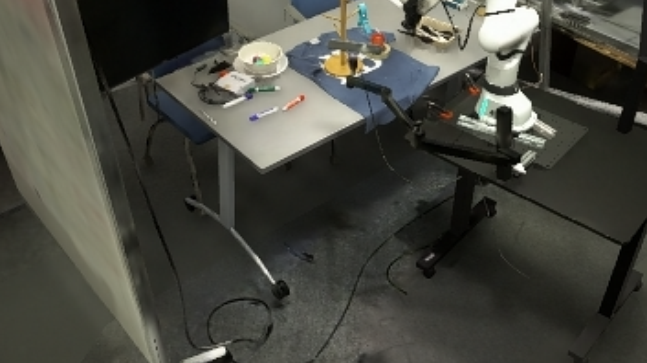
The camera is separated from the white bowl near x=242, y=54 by 2.96 m.
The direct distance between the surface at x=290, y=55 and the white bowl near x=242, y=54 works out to 0.21 m.
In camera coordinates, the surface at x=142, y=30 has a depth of 2.55 m.
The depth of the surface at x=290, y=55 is 3.04 m.
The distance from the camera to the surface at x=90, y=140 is 1.85 m.
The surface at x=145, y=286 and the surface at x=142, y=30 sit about 0.93 m from each other.
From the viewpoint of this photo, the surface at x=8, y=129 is 2.78 m away.
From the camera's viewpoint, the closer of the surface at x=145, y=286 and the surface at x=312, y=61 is the surface at x=145, y=286.
